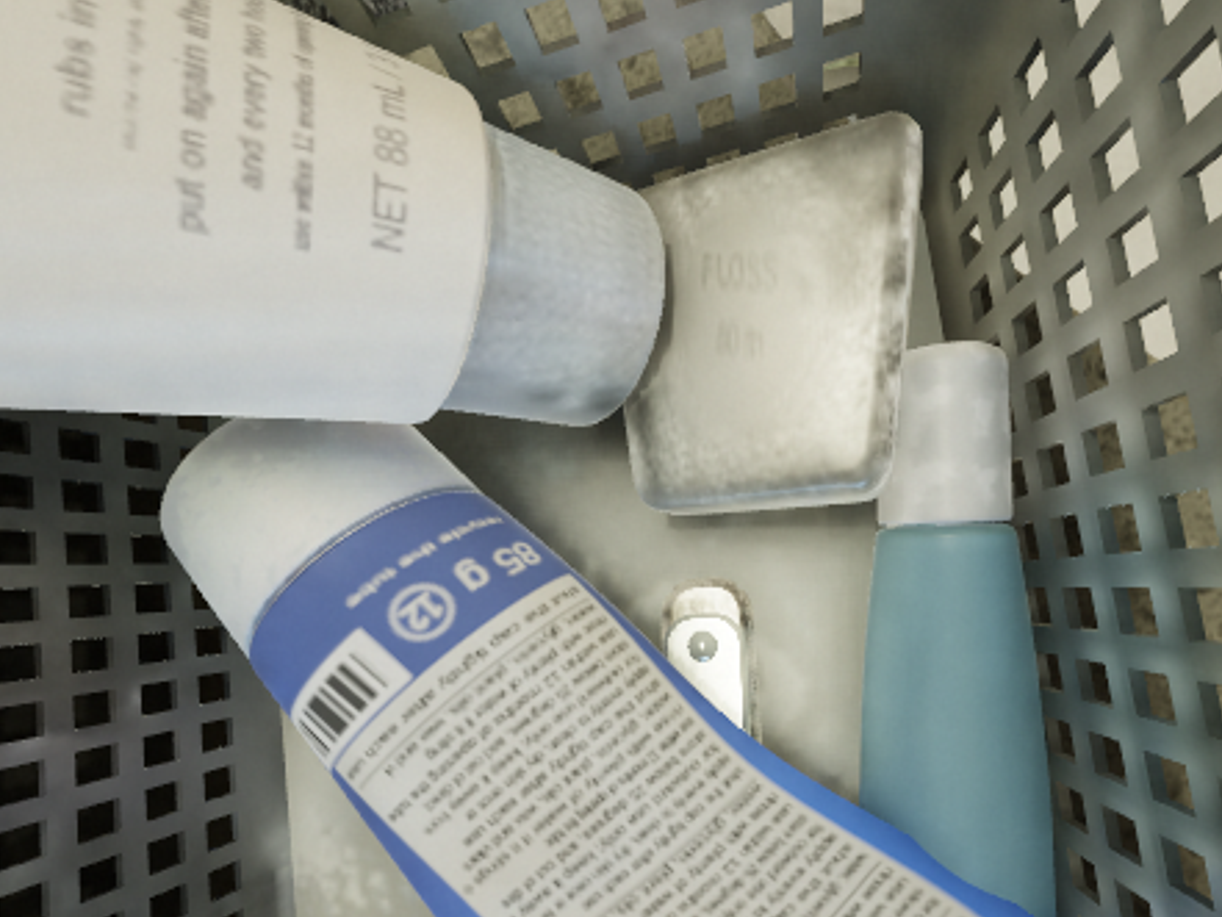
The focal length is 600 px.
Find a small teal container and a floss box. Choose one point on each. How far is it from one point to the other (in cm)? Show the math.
Small teal container: at (965, 743), depth ≈ 7.6 cm
Floss box: at (816, 245), depth ≈ 7.6 cm
Difference in the image plane ≈ 6.6 cm
Depth difference = 7.6 − 7.6 = 0.0 cm
Distance = √(difference in the image plane² + depth difference²) = √(6.6² + 0.0²) = 6.6 cm
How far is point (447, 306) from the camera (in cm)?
6.1
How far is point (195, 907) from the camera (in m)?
0.100
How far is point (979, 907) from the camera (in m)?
0.079
